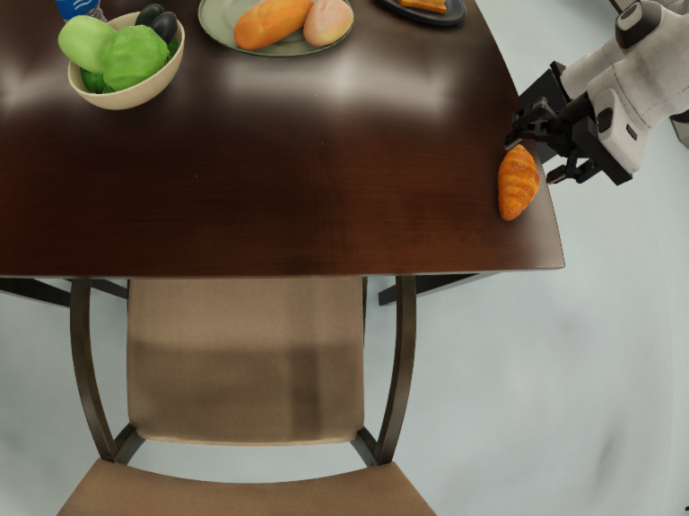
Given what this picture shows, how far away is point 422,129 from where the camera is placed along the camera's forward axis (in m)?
0.48

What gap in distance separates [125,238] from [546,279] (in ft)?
5.35

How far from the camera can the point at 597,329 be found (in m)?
1.46

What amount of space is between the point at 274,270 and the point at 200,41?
383 mm

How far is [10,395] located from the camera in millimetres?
756

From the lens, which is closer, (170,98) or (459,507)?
(170,98)

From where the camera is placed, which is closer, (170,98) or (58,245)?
(58,245)

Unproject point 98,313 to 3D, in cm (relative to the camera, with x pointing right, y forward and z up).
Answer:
(-83.3, 94.0, -19.0)

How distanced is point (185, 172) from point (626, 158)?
50.2 cm

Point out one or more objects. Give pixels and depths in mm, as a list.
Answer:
- black plate [443, 20]: 553 mm
- pale bread [331, 21]: 419 mm
- bowl [152, 86]: 340 mm
- orange croissant [517, 172]: 457 mm
- green toy vegetable [144, 57]: 307 mm

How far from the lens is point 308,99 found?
442 millimetres

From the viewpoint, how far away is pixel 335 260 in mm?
397

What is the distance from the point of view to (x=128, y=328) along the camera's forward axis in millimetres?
572

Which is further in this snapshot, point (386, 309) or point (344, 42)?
point (386, 309)

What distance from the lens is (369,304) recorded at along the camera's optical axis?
1185mm

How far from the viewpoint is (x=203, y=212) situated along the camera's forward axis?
0.37 m

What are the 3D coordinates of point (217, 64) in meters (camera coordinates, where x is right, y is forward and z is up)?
(-0.186, 0.422, 0.285)

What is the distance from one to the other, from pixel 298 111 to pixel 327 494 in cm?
56.4
